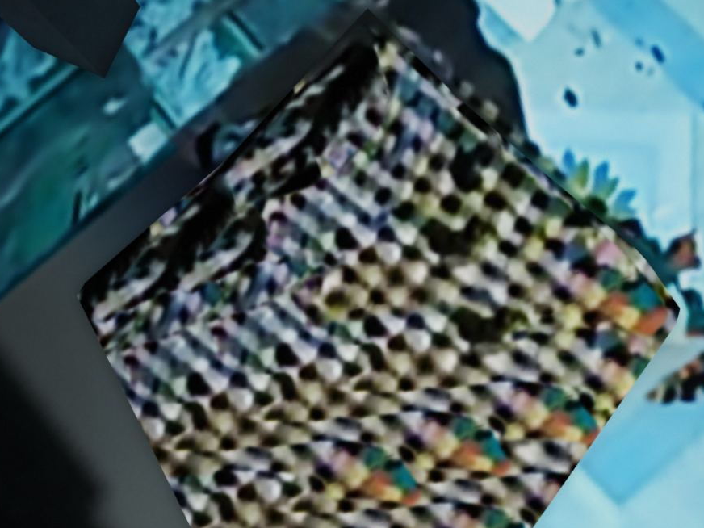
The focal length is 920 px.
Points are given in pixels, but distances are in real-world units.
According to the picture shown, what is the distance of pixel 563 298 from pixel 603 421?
82 mm

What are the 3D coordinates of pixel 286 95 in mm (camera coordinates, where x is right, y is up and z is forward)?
(-44, 114, 622)

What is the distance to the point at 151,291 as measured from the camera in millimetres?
604

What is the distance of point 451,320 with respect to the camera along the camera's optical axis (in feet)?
1.93

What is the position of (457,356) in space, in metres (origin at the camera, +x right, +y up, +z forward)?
(0.067, -0.059, 0.585)

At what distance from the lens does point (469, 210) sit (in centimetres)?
59.8

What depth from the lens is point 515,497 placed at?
57.0 cm

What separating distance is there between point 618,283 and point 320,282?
191 millimetres

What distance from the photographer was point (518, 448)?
0.57 metres

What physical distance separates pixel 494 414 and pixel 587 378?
0.208 feet

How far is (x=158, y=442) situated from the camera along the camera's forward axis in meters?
0.59

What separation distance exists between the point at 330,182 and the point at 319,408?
14.7 centimetres

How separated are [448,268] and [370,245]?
5.3 cm

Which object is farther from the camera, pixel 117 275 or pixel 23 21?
pixel 117 275

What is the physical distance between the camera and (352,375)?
0.59 meters

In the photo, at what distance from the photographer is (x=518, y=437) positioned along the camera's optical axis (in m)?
0.57

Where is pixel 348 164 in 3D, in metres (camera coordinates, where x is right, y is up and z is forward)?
(-0.002, 0.066, 0.607)

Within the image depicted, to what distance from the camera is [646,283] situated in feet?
1.92

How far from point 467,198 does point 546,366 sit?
12.0 centimetres
